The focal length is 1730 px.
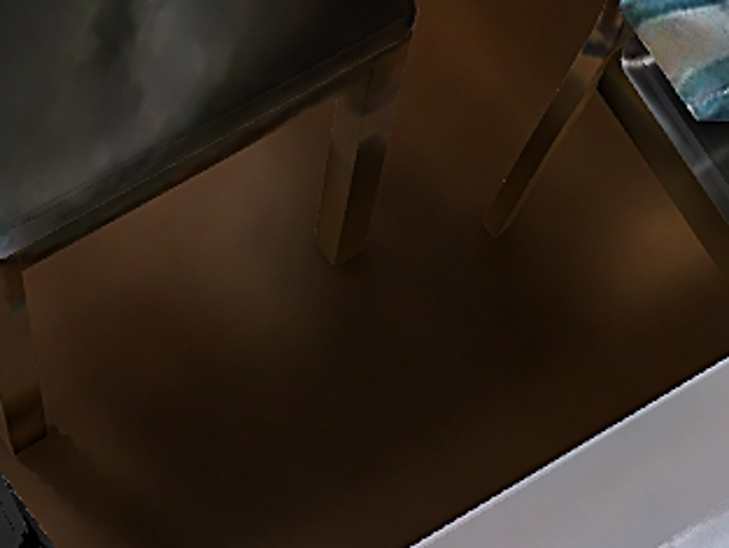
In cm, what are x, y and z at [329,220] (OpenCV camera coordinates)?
(-3.3, -5.1, 164.2)

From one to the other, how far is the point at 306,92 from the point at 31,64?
210mm

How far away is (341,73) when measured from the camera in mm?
1362

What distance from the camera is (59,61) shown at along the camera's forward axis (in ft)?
4.215

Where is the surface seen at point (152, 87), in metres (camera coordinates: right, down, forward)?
(-0.158, -0.139, 1.283)

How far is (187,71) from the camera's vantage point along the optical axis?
1292mm

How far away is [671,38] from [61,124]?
44.8cm

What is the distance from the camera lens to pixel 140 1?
131.7cm

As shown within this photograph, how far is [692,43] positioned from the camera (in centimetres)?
126.0

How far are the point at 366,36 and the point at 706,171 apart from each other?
27.6 centimetres

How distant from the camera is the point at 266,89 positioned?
4.244ft

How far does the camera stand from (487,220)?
5.569 feet

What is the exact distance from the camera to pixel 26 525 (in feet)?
1.712

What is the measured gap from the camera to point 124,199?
1303 millimetres

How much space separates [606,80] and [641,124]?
5.1cm

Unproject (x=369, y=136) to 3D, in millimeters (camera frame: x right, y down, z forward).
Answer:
(4, -118, 1490)

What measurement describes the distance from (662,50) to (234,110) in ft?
1.035

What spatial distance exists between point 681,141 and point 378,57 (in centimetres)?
24.5
